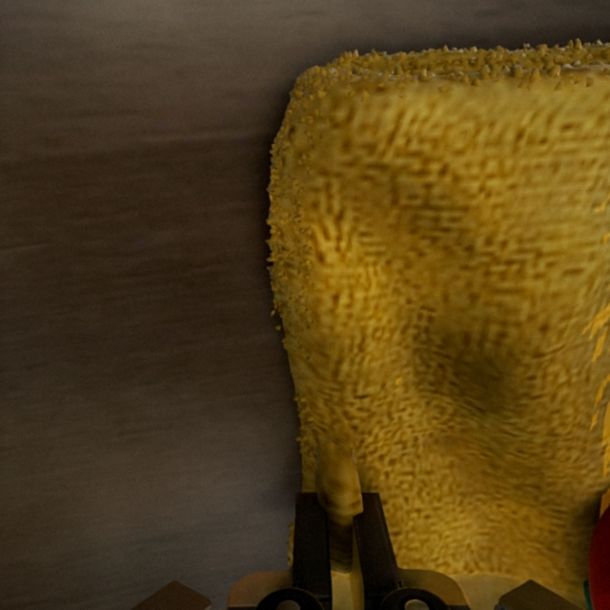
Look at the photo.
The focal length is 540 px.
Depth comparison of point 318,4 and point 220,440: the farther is point 220,440.
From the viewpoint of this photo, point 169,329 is 5 inches away.
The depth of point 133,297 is 5 inches.
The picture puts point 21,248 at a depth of 4 inches.
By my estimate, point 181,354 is 5 inches from the camera.
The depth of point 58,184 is 4 inches.
